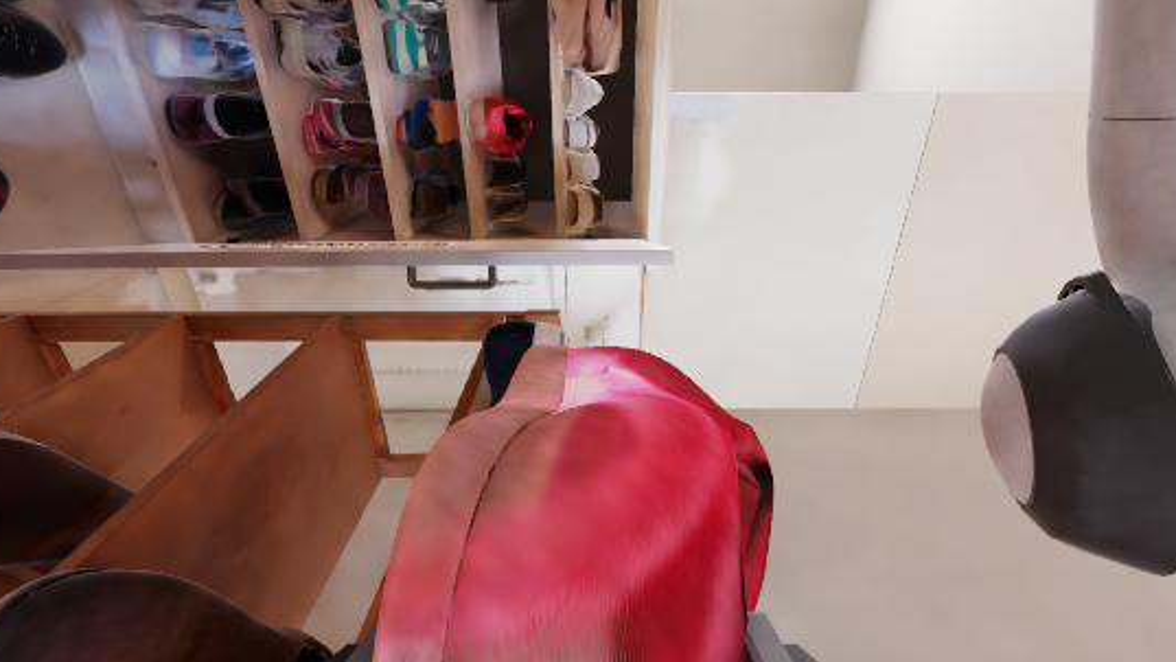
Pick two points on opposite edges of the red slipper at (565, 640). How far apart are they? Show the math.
Physical size: about 6.2 cm
Edge pixels: (377, 632), (744, 648)
Size in the image = sqrt((744 - 377)^2 + (648 - 632)^2) = 367 px
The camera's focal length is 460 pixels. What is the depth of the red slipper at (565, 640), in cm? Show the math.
Distance = focal length * physical size / size in the image = 460 * 6.2 / 367 = 7.8 cm
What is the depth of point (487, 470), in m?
0.094
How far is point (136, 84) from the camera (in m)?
0.776
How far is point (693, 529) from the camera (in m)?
0.089
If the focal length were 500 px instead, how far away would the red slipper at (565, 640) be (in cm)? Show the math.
Distance = focal length * physical size / size in the image = 500 * 6.2 / 367 = 8.4 cm
